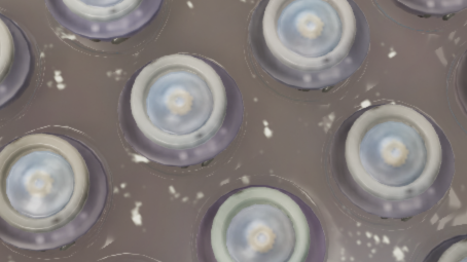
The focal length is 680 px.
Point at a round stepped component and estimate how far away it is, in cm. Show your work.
Position in the image: (23, 211)
Endpoints: (43, 132), (43, 251)
Span in the image = 251 - 132 = 119 px
True span: about 3.6 cm
Depth = focal length * true span / span in the image = 680 * 3.6 / 119 = 20.6 cm
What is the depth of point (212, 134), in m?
0.210
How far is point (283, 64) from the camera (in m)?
0.218
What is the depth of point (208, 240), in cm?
20.7
